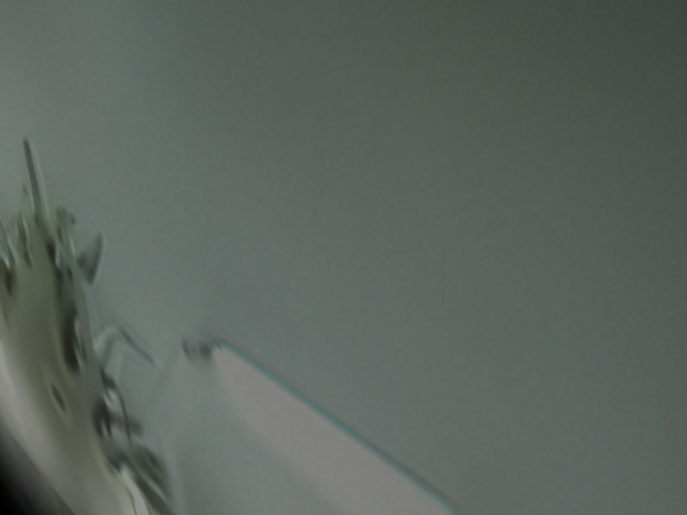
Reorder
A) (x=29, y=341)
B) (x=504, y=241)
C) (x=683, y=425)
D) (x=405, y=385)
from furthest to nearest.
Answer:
1. (x=29, y=341)
2. (x=405, y=385)
3. (x=504, y=241)
4. (x=683, y=425)

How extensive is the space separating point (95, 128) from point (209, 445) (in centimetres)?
10.7

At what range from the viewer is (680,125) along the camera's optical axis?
0.443 feet

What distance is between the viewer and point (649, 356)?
0.496 feet

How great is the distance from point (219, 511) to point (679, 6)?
239 millimetres

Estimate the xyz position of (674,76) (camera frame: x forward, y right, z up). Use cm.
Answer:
(13.4, 4.4, 2.4)

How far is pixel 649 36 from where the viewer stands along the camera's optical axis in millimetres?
135

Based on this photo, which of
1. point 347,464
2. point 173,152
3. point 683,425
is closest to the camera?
point 683,425

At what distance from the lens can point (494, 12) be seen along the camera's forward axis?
0.517 feet

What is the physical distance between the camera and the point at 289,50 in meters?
0.211

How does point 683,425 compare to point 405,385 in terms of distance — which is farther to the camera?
point 405,385

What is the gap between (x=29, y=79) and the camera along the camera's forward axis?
363 mm

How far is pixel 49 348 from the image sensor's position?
1.459ft

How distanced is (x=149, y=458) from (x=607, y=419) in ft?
0.788

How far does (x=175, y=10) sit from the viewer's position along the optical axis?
0.250 m

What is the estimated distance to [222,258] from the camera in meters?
0.267

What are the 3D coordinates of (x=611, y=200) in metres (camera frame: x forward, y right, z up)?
(0.149, 0.040, 0.008)

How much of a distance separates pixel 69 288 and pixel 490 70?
269 millimetres

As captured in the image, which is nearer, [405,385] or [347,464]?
[405,385]

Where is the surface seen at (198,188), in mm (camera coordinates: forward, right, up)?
(268, -39, 19)

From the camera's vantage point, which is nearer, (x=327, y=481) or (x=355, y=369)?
(x=355, y=369)

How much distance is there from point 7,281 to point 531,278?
36.1 cm

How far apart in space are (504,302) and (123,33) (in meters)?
0.156
